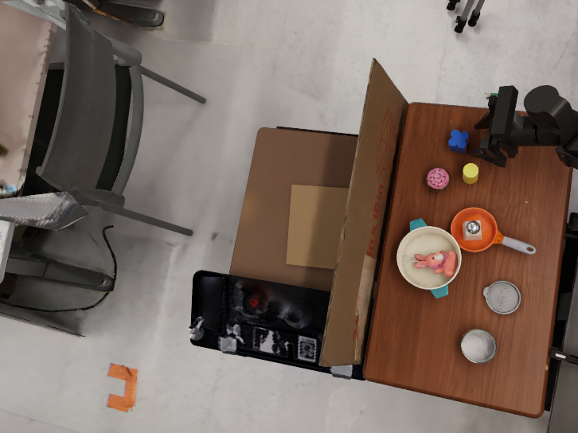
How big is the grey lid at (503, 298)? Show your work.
True span ≈ 6.6 cm
Edge pixels: (495, 281), (511, 313)
Apparent span = √((511 − 495)² + (313 − 281)²) = 36 px
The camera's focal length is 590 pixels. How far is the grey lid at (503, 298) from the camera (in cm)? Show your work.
Depth = focal length × true span ÷ apparent span = 590 × 6.6 ÷ 36 = 108.2 cm
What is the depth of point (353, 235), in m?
1.155
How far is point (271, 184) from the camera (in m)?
1.474
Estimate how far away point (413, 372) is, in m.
1.182
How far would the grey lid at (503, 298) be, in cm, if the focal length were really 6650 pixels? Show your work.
Depth = focal length × true span ÷ apparent span = 6650 × 6.6 ÷ 36 = 1219.2 cm
